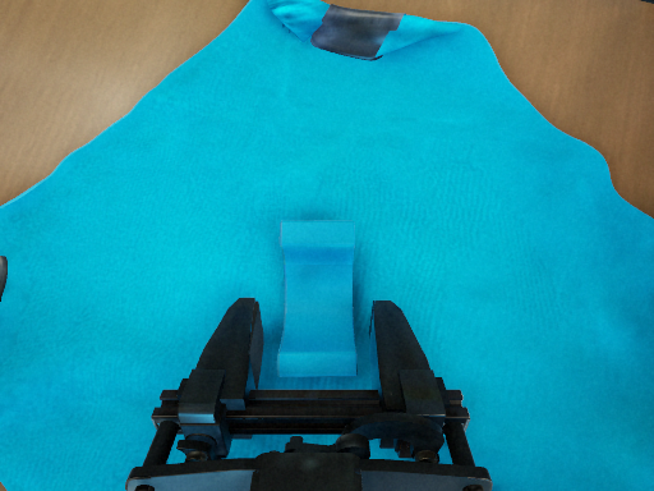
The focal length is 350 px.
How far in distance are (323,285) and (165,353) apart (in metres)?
0.078

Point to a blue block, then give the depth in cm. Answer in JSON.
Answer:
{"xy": [307, 248], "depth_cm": 14.2}

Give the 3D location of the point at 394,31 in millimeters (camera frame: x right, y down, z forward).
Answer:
(33, -104, 171)

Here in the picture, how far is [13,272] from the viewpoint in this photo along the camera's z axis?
16.3 centimetres

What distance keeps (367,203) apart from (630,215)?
12.8 centimetres

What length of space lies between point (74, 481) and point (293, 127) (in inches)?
7.30

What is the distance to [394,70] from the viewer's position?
0.183m

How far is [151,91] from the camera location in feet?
0.583

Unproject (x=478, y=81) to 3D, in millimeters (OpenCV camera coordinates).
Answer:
(77, -84, 180)

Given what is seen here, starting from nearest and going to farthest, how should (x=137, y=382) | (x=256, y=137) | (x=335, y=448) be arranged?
(x=335, y=448) → (x=137, y=382) → (x=256, y=137)

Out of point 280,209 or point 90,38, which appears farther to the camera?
point 90,38

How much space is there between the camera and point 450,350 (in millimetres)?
157

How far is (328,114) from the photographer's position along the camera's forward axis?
0.179m

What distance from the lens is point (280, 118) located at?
0.177m

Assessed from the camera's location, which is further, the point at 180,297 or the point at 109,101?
the point at 109,101

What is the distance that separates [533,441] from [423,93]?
17.1cm

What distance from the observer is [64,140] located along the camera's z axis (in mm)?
180

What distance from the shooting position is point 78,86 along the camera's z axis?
184 mm
